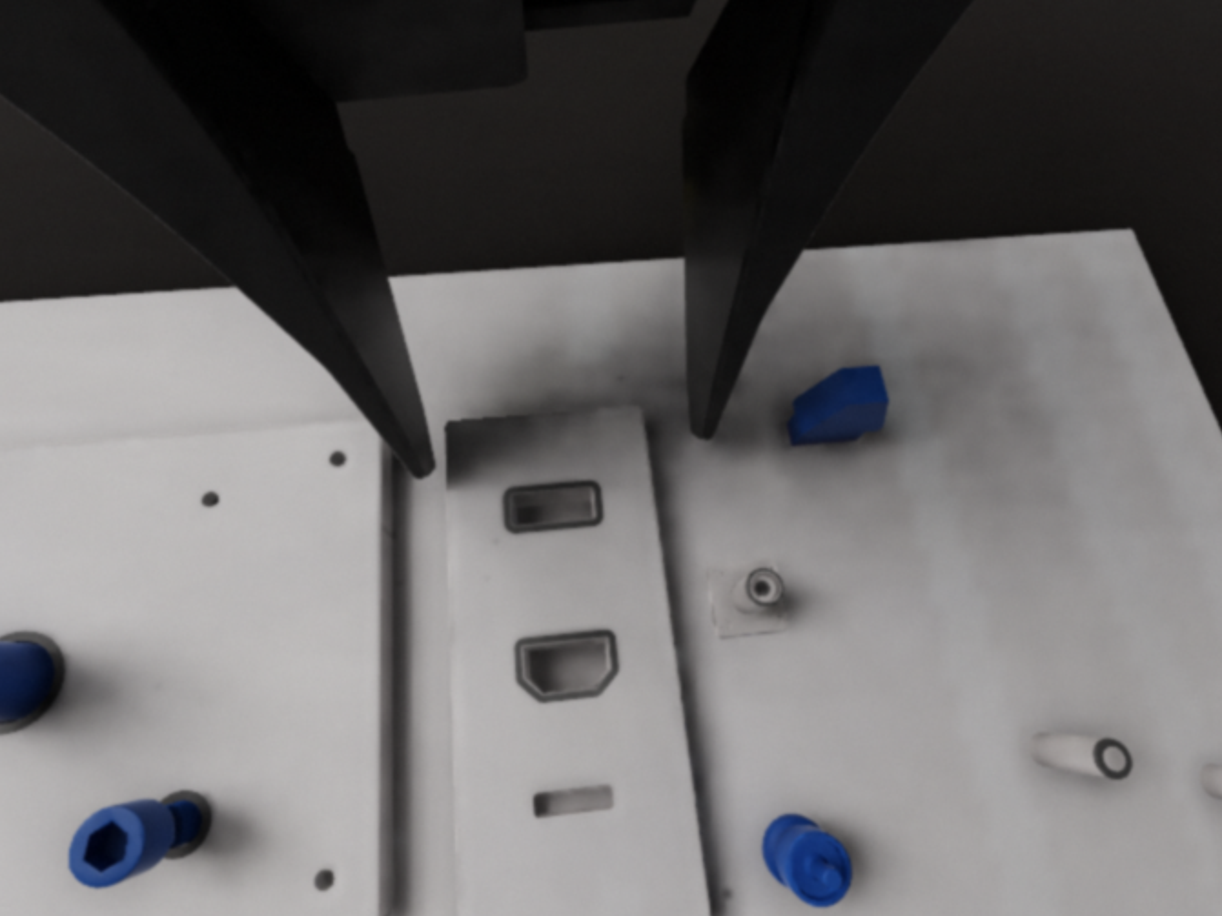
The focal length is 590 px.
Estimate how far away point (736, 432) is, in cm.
15.8
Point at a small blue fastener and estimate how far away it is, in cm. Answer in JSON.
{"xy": [130, 827], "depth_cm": 10.2}
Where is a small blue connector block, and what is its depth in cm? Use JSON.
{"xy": [860, 388], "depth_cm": 13.4}
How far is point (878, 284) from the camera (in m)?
0.174
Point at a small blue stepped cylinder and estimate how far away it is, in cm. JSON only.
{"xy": [794, 847], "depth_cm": 11.6}
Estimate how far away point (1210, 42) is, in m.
0.218
